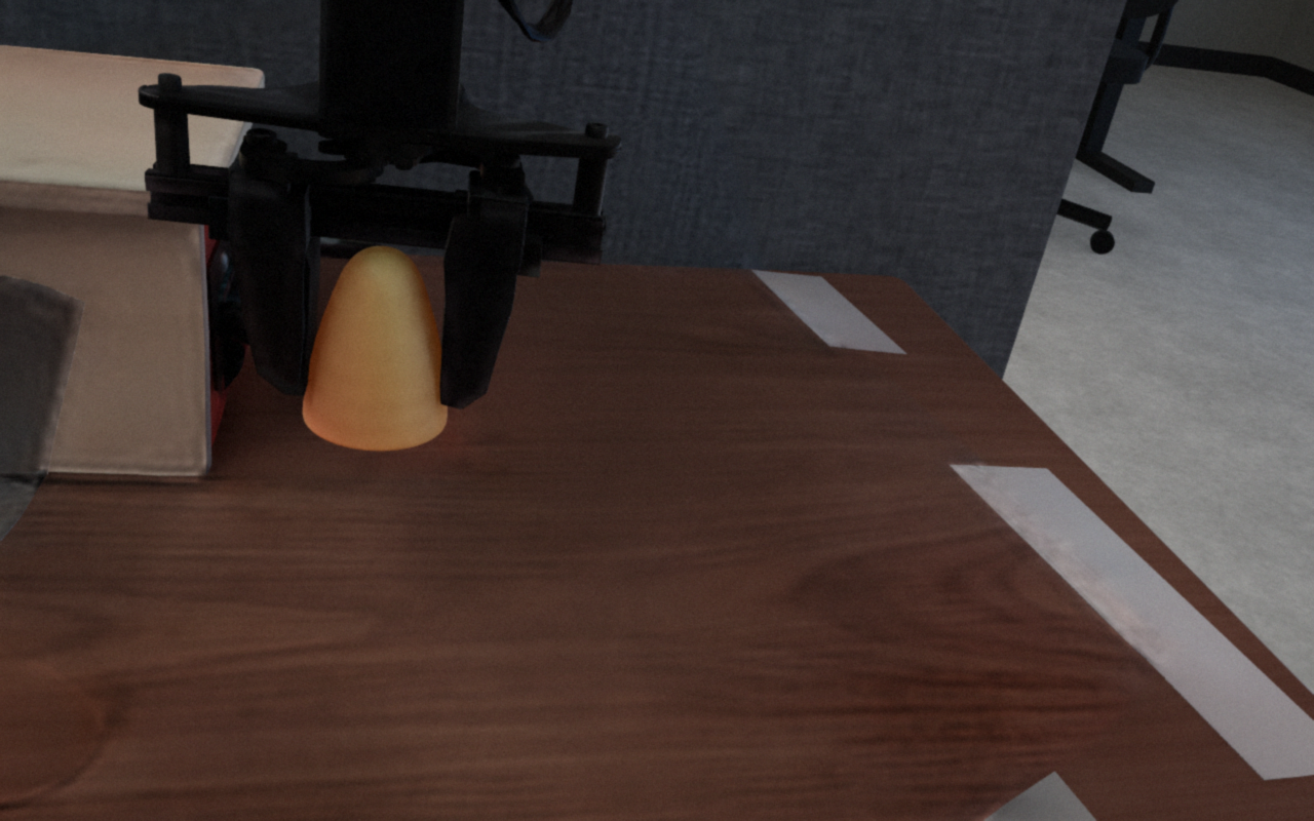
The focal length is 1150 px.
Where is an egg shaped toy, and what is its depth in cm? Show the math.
Position in the image: (379, 330)
Edges: (375, 246), (375, 450)
Span in the image = 450 − 246 = 204 px
Actual span ≈ 4.7 cm
Depth = focal length × actual span ÷ span in the image = 1150 × 4.7 ÷ 204 = 26.5 cm
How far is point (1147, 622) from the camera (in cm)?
37.7
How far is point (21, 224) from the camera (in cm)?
32.2
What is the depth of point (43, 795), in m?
0.257
